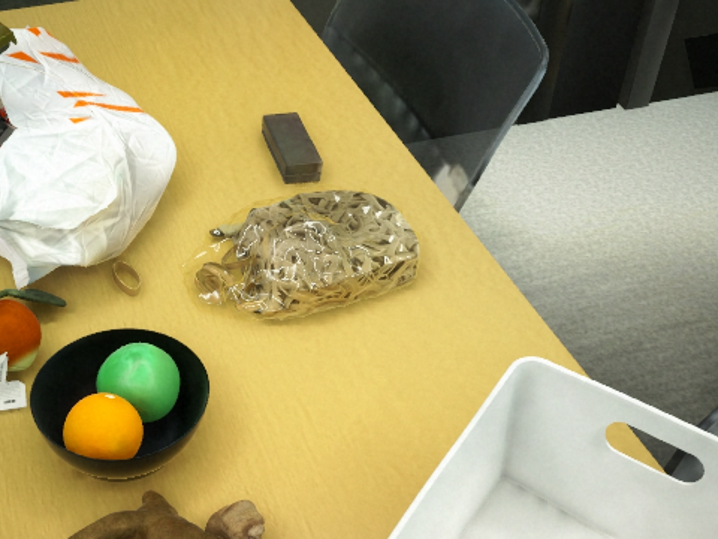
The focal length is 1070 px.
object width the dark grey block: 0.2 ft
the green toy apple or the dark grey block in front: the green toy apple
